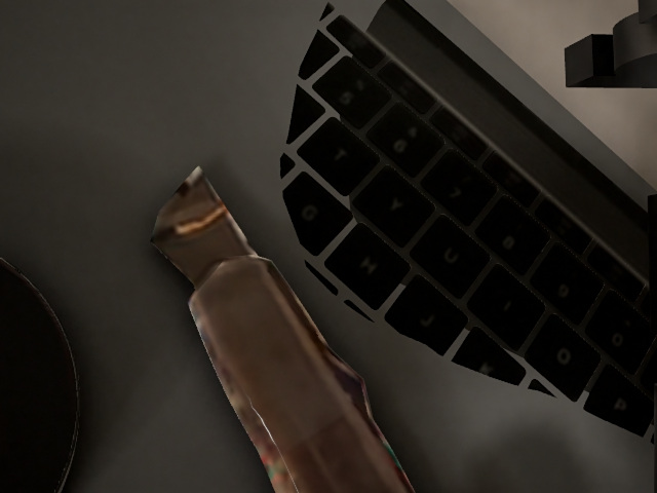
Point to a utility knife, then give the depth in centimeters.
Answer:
[297, 401], 15.4 centimeters

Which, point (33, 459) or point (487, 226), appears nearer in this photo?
point (33, 459)

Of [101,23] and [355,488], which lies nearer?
[355,488]

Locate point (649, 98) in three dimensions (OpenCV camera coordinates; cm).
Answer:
(10.9, -5.0, 26.6)

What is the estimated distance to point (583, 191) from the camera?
8.64 inches

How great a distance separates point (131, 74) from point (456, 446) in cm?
11.5

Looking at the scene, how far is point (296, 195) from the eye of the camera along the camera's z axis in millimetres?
188

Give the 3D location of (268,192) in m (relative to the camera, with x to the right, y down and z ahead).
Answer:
(-0.014, -0.013, 0.186)

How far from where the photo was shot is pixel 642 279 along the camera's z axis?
0.702 ft

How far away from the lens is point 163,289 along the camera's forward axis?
16.8 cm

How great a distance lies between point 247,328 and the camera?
0.158 metres

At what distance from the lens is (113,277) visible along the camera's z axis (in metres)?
0.165

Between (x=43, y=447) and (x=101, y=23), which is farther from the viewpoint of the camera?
(x=101, y=23)

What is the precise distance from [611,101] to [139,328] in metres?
0.176

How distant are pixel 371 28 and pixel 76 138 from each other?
0.088 m

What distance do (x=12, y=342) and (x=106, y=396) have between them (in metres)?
0.026

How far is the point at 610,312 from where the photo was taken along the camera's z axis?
0.206 meters

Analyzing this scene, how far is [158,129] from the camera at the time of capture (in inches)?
7.19
